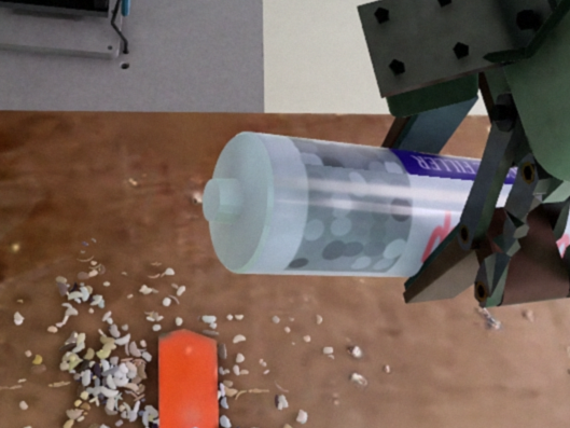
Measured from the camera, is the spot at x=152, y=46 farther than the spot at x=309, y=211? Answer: Yep.
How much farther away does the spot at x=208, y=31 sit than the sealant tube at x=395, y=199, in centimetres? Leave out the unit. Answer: 87.3
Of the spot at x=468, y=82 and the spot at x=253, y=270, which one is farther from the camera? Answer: spot at x=253, y=270
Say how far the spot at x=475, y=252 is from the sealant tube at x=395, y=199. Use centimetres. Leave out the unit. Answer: 3.7
